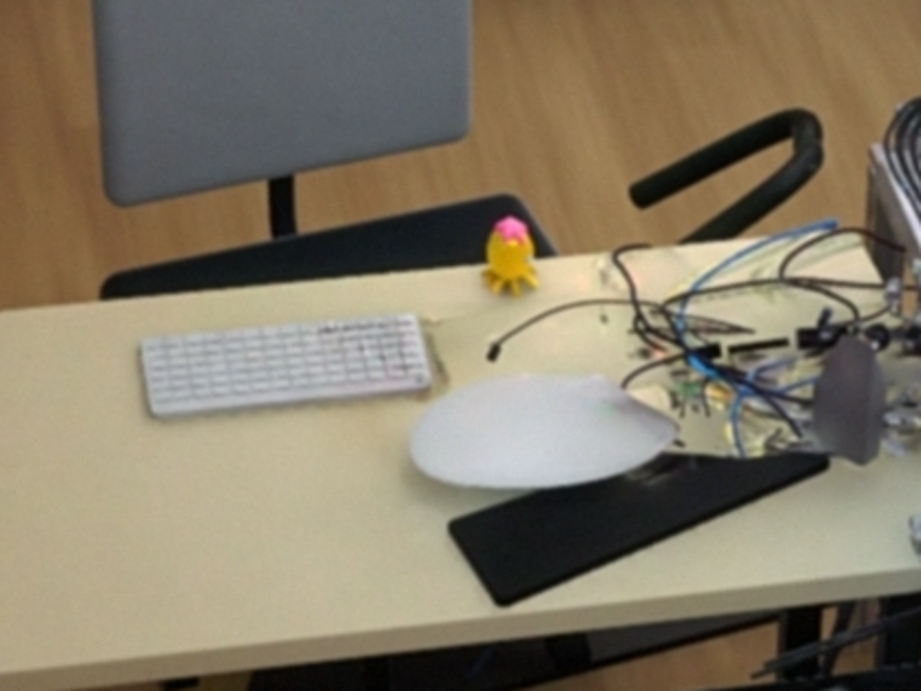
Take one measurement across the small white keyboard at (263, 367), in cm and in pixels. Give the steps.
True size: about 28.0 cm
Edge pixels: (144, 379), (424, 351)
Apparent size = sqrt((424 - 144)^2 + (379 - 351)^2) = 281 px
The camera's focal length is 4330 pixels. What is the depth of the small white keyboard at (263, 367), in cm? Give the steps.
Depth = focal length * true size / apparent size = 4330 * 28.0 / 281 = 431.5 cm
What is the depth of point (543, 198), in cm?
585.4
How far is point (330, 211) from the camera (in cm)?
580.2
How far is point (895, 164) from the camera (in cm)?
463.5
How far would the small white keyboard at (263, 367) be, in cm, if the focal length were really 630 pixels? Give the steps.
Depth = focal length * true size / apparent size = 630 * 28.0 / 281 = 62.8 cm
